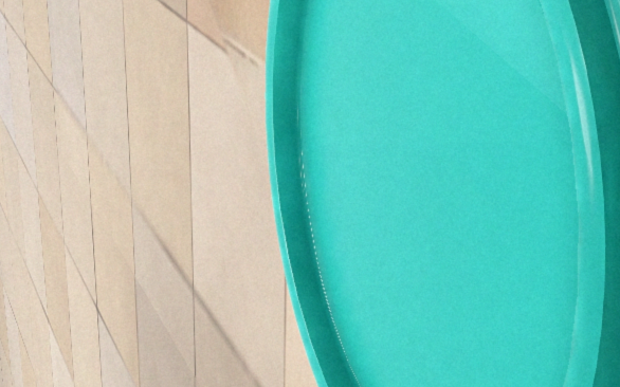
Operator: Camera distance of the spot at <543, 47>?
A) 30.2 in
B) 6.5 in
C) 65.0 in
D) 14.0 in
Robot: B)
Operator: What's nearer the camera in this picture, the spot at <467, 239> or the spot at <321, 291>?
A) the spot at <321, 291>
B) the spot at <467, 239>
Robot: B)
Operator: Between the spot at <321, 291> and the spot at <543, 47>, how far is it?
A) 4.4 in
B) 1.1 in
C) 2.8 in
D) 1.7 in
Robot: A)
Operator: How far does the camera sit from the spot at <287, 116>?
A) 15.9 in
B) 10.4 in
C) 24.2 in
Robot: B)
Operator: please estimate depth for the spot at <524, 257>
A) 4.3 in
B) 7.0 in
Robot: B)
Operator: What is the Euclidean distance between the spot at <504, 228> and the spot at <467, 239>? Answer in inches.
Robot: 0.5 in
